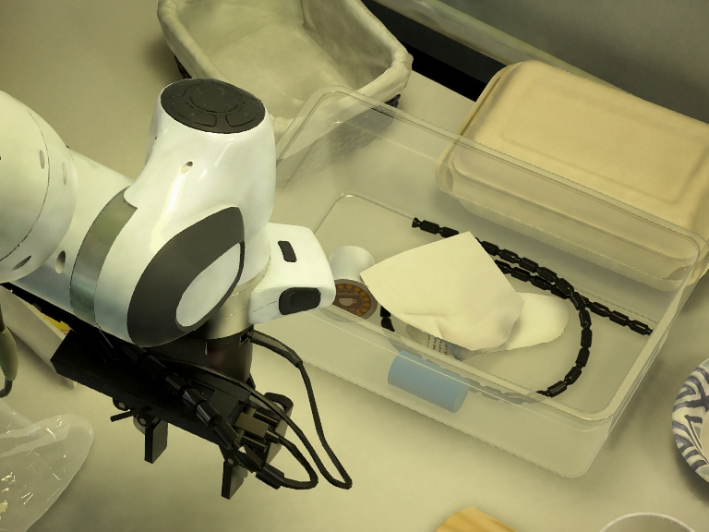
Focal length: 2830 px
(1) In this picture, how far from the camera is the point at (x=618, y=454)?
[A] 3.1 m [B] 2.2 m
Solution: B
(2) Which one is more distant from the lens: the point at (x=122, y=272) or the point at (x=210, y=42)?
[A] the point at (x=210, y=42) [B] the point at (x=122, y=272)
Solution: A
(3) how far is it the paper towel at pixel (x=469, y=308) to the point at (x=344, y=274)
No need to be exact.
Solution: 0.1 m.
(4) In this picture, how far from the camera is the paper towel at pixel (x=469, y=308)?
[A] 2.3 m [B] 3.4 m
Solution: A
